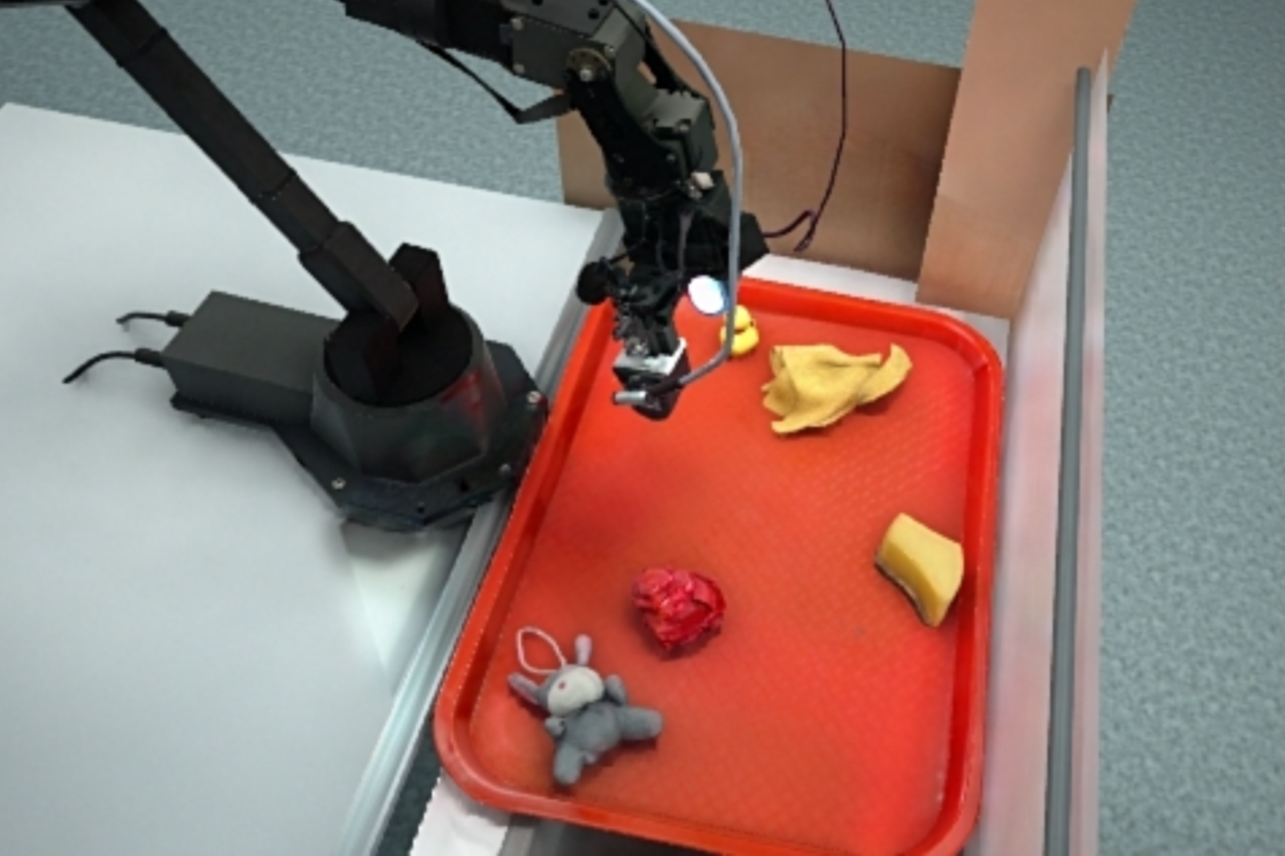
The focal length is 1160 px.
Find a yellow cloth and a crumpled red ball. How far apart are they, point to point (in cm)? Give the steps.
Yellow cloth: pixel (824, 390), depth: about 78.6 cm
Crumpled red ball: pixel (670, 603), depth: about 66.8 cm
Difference in the image plane: about 15.2 cm
Depth difference = 78.6 - 66.8 = 11.8 cm
Straight-line distance = sqrt(difference in the image plane^2 + depth difference^2) = sqrt(15.2^2 + 11.8^2) = 19.2 cm
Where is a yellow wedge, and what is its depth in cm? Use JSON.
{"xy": [927, 581], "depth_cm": 70.2}
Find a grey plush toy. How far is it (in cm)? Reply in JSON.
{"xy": [592, 692], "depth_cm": 62.6}
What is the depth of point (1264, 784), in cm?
143.2
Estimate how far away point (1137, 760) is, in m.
1.441
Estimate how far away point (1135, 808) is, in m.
1.401
